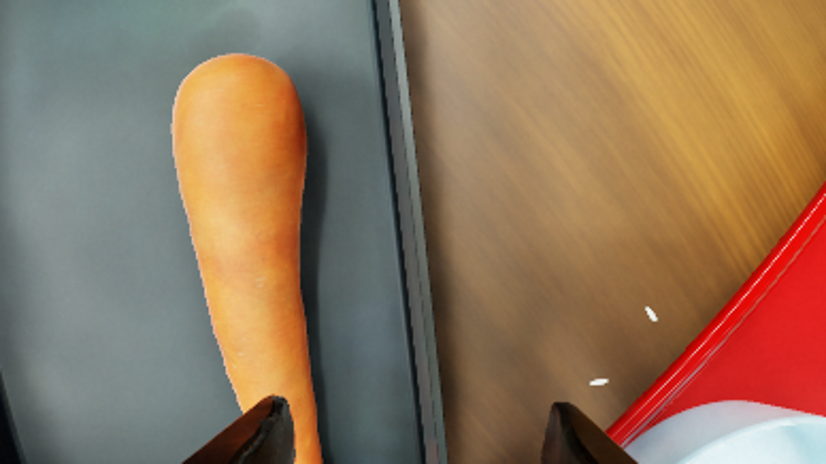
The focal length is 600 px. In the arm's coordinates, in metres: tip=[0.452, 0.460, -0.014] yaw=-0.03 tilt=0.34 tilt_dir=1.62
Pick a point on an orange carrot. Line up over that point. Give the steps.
Orange carrot: pixel (243, 205)
Where the gripper would land: (425, 350)
Gap right in the picture ≈ -0.047 m
Gap up in the picture ≈ 0.035 m
Picture right, in the arm's axes = (cos(yaw), sin(yaw)) = (cos(-0.03), sin(-0.03)) = (1.000, -0.030)
Picture up, in the arm's axes = (-sin(yaw), cos(yaw)) = (0.030, 1.000)
Move = gap right · picture right + gap up · picture up = -0.047 · (1.000, -0.030) + 0.035 · (0.030, 1.000) = (-0.046, 0.036) m
New position = tip + move = (0.452, 0.460) + (-0.046, 0.036) = (0.406, 0.496) m
Distance to move = √((-0.046)² + 0.036²) = 0.058 m
Lined up to begin with (within 0.02 m)? 0.058 ≥ 0.02, so no
